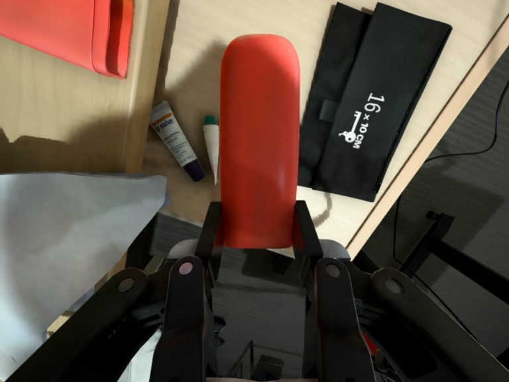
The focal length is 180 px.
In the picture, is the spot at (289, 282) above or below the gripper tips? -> The spot at (289, 282) appears below the gripper tips in the picture.
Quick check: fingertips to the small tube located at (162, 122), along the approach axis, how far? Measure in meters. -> Looks like 0.100 meters.
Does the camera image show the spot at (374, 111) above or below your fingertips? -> The spot at (374, 111) appears above the fingertips in the camera image.
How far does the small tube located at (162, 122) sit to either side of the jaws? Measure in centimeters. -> It comes to 9.3 centimeters left.
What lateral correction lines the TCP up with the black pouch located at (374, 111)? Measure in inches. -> I'd say 4.7 inches right.
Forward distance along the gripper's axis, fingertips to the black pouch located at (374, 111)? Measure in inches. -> Looks like 4.3 inches.
